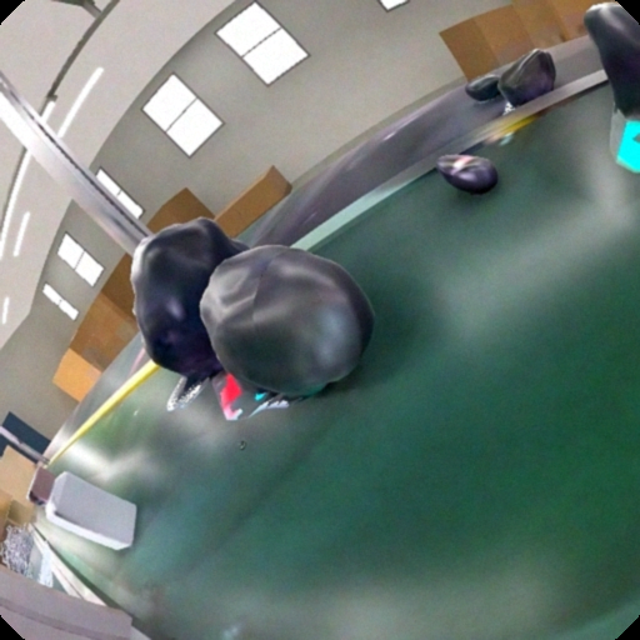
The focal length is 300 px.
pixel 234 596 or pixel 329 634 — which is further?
pixel 234 596

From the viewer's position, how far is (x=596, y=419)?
0.079 metres

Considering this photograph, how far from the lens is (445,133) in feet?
1.176

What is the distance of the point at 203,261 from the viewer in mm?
226

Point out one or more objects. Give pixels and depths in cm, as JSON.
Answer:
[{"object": "white bottle", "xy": [105, 519], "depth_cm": 20.2}]

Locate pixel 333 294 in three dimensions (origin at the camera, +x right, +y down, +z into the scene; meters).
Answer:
(0.006, -0.012, 0.138)

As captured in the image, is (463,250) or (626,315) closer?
(626,315)

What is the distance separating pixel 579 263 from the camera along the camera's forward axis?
0.399ft

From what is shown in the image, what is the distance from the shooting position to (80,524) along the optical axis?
176mm

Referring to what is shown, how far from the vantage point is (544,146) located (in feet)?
0.644

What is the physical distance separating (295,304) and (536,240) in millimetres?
156

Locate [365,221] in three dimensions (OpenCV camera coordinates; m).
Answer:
(0.051, -0.110, 0.322)

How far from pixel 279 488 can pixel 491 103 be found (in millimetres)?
569

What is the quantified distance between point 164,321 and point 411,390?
0.214 metres

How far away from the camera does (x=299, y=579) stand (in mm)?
112

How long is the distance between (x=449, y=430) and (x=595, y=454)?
0.227ft

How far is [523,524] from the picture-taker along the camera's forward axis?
76 mm

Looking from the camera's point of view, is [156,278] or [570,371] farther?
[156,278]
